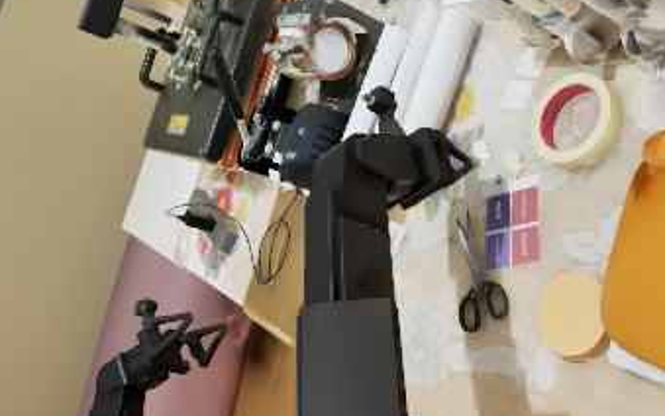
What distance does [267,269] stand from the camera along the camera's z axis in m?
1.304

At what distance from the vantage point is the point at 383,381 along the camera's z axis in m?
0.543

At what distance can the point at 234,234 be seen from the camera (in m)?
1.440

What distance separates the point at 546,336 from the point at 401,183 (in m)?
0.224

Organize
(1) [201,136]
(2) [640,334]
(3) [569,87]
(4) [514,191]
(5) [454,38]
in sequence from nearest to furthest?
(2) [640,334] → (3) [569,87] → (4) [514,191] → (5) [454,38] → (1) [201,136]

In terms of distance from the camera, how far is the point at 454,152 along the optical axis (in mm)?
821

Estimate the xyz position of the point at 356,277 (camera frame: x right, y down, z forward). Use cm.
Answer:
(2.2, 6.3, 63.5)

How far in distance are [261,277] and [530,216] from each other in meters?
0.633

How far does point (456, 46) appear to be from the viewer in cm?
95.6

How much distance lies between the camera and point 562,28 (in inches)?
29.32

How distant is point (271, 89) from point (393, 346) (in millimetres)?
686

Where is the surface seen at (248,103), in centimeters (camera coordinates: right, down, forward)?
(-15.9, -20.0, 132.8)

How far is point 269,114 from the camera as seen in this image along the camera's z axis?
116.5 centimetres

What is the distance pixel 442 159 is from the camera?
0.781m

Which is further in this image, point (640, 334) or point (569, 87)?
point (569, 87)

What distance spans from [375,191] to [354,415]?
0.253 metres

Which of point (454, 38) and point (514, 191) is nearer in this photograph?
point (514, 191)
